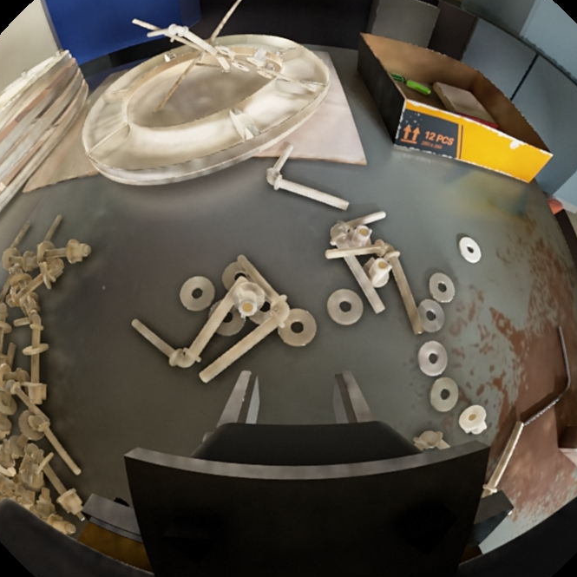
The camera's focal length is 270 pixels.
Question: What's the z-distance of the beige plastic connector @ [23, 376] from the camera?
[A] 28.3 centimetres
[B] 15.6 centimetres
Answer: B

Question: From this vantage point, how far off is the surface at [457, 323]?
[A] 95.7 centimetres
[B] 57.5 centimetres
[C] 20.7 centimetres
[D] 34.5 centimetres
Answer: C

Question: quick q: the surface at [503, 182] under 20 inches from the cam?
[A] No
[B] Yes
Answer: B

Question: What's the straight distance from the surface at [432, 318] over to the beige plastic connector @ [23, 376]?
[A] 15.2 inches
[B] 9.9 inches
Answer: A

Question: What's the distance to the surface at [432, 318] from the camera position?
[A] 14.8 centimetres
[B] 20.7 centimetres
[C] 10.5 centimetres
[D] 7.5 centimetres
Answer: B

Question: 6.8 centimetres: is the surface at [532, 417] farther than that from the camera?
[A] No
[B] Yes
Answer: B

